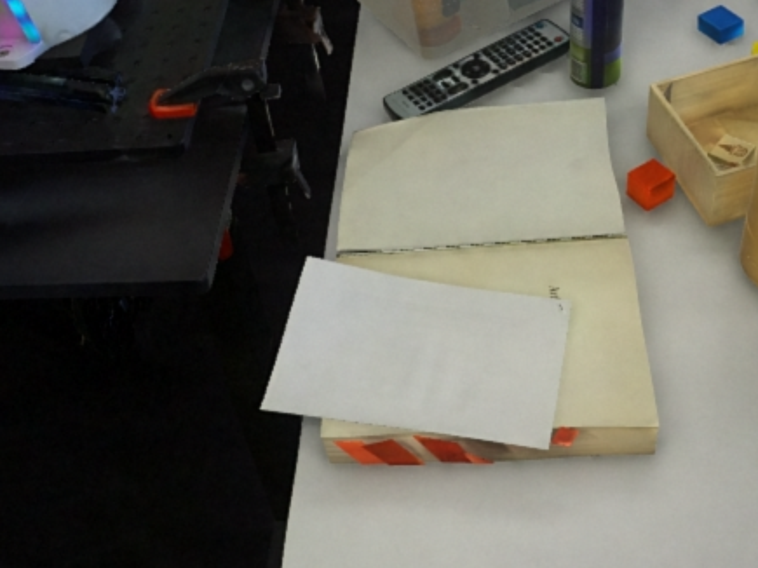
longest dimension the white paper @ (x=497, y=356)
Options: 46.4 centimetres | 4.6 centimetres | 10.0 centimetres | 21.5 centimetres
21.5 centimetres
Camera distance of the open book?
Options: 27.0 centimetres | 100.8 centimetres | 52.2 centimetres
100.8 centimetres
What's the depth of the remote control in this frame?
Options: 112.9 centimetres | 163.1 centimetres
112.9 centimetres
